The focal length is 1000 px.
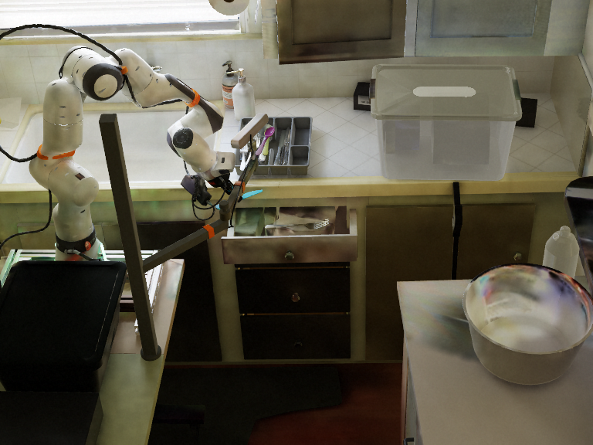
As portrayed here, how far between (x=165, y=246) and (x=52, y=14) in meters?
0.925

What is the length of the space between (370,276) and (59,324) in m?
1.207

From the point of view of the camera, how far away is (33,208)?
3377 millimetres

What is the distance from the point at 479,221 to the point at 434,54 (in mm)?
576

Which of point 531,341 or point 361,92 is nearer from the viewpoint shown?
point 531,341

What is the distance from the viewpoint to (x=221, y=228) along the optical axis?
278.6cm

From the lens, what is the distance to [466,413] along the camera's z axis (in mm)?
2542

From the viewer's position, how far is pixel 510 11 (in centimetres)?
315.5

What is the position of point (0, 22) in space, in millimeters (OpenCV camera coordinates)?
(-1060, -718, 3567)

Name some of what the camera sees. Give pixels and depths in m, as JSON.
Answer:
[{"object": "bowl", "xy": [517, 334], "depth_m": 2.752}, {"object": "clear plastic storage bin", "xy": [449, 153], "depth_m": 3.183}]

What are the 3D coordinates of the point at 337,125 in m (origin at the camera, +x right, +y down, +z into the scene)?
(0.148, -0.347, 3.567)

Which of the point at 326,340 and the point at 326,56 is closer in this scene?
the point at 326,56

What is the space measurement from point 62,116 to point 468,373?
1308 mm

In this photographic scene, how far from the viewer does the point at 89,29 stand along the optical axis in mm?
3567

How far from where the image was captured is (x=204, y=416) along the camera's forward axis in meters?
3.578

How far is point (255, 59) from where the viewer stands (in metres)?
3.625

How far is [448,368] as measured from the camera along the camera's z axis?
2665mm

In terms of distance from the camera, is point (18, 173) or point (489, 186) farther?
point (18, 173)
